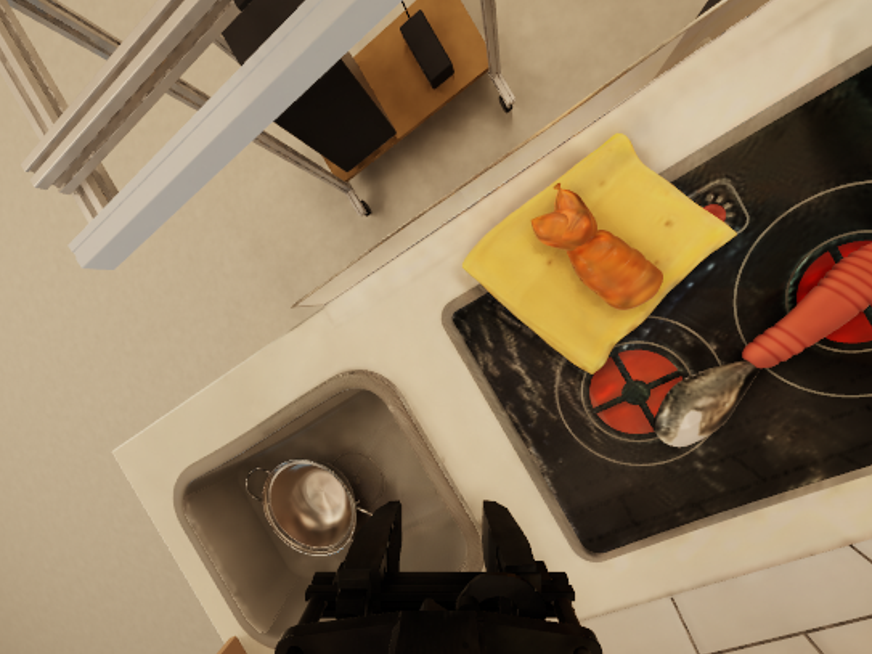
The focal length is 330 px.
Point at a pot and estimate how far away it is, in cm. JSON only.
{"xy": [305, 513], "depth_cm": 33.7}
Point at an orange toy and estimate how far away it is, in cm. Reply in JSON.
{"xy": [598, 251], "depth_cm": 16.9}
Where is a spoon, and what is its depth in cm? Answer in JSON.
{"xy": [694, 421], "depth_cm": 18.1}
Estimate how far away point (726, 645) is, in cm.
17.3
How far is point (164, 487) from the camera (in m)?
0.290
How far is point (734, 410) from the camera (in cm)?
18.3
